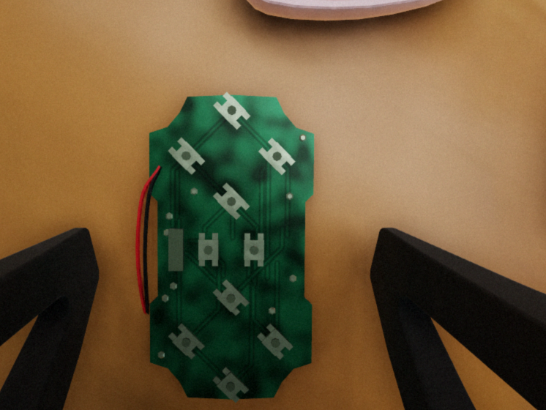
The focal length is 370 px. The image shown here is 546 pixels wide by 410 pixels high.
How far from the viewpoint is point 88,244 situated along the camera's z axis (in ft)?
0.251

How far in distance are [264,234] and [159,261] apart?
26 millimetres

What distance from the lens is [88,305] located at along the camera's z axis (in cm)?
7.7

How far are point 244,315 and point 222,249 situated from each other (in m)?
0.017

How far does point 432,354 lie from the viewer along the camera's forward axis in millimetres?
70

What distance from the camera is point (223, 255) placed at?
89 mm

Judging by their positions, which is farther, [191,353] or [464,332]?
[191,353]

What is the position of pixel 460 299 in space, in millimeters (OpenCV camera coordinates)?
(26, 13, 55)

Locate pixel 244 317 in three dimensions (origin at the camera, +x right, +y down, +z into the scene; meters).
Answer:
(-0.007, 0.027, 0.091)

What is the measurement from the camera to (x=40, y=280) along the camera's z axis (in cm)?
5.8

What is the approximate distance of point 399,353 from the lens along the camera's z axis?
7.4 centimetres

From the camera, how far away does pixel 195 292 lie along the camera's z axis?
0.089m

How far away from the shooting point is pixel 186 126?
86 millimetres

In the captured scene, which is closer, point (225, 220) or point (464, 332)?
point (464, 332)

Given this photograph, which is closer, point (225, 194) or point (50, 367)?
point (50, 367)

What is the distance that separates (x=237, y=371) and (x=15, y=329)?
54mm

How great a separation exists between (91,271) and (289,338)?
0.162 feet
